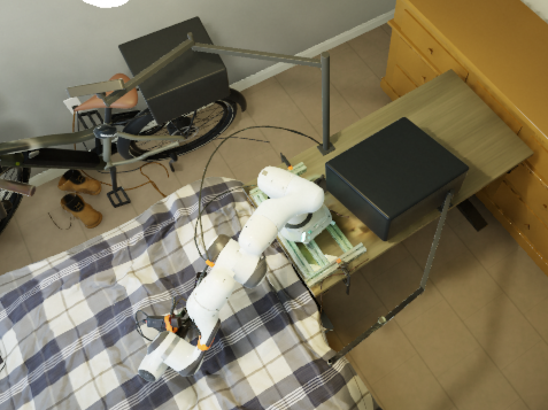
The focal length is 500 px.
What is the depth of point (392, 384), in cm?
255.7
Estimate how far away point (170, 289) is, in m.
2.065
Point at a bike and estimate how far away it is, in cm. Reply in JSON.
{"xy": [174, 94], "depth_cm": 220.1}
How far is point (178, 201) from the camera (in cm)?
223.2
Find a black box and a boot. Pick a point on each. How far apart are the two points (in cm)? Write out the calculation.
Black box: pixel (406, 154), depth ≈ 205.0 cm
Boot: pixel (83, 208), depth ≈ 286.2 cm
Offset across the image ≈ 175.8 cm
Depth offset = 286.2 − 205.0 = 81.2 cm
Distance = √(offset across the image² + depth offset²) = √(175.8² + 81.2²) = 193.6 cm
